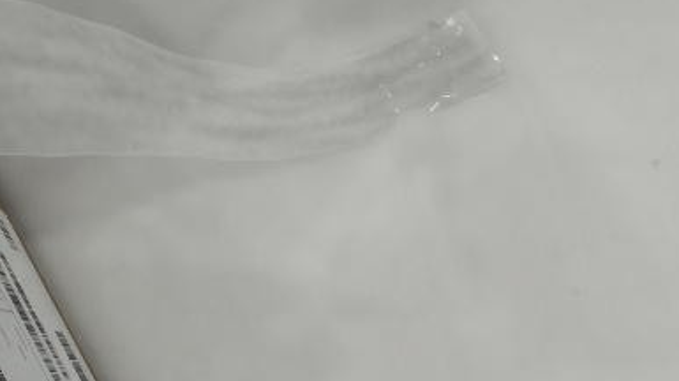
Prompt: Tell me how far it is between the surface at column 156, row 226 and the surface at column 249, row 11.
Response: 0.128 m

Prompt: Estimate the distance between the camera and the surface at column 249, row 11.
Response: 0.311 m

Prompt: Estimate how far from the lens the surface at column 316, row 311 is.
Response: 0.268 m

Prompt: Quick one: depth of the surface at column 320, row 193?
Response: 0.285 m

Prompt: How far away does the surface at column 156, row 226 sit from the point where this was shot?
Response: 0.269 m

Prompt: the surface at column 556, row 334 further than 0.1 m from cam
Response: Yep

